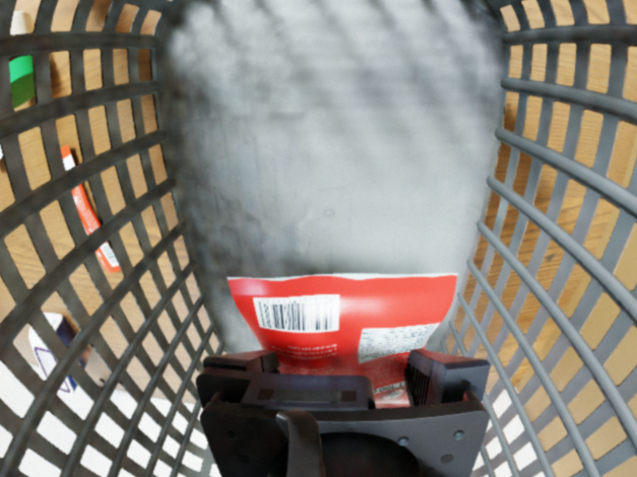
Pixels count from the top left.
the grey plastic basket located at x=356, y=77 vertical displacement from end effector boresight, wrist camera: Up by 17.9 cm.
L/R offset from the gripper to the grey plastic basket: Right by 0.6 cm.
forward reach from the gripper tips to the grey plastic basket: 1.7 cm.
